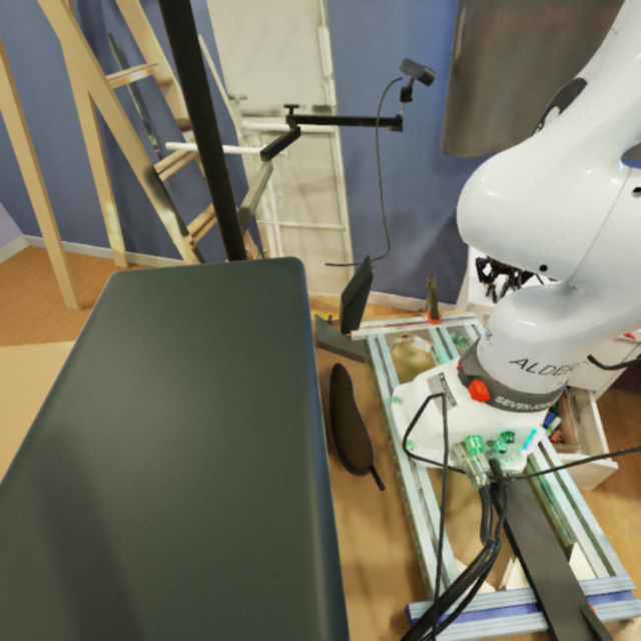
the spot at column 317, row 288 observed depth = 68.3in
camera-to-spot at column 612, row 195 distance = 11.3in
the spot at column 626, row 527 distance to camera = 46.1in
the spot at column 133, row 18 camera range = 51.2in
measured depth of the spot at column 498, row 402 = 17.8in
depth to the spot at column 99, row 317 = 21.0in
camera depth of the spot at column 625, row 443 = 54.1in
